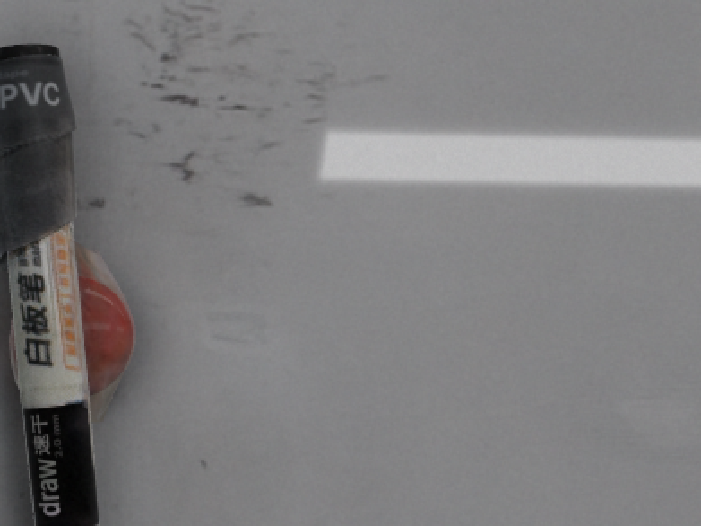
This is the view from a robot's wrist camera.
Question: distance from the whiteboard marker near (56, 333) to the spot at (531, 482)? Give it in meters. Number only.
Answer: 0.120

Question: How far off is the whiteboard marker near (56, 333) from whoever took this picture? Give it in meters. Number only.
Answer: 0.295

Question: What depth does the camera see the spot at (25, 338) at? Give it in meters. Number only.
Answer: 0.295

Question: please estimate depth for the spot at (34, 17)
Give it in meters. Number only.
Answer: 0.322

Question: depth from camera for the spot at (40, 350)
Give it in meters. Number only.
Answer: 0.295

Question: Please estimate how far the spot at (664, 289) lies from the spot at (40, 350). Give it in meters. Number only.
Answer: 0.150

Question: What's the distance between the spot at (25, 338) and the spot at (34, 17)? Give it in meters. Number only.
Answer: 0.081

